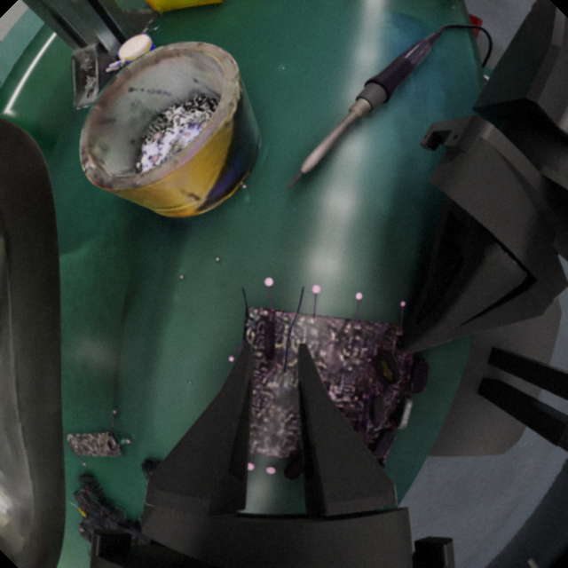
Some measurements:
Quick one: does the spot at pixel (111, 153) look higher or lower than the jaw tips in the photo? higher
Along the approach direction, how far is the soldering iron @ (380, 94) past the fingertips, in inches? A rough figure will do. 4 inches
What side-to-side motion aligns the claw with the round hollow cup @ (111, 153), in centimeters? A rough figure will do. left 10 centimeters
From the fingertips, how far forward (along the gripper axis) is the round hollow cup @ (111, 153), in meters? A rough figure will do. 0.07 meters
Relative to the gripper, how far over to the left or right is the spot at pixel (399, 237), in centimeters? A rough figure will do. right 7 centimeters
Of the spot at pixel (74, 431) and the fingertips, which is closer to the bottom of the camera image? the spot at pixel (74, 431)
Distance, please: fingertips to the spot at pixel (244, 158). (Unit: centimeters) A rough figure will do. 10 centimeters
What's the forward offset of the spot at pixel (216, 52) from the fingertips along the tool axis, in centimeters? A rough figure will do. 7 centimeters
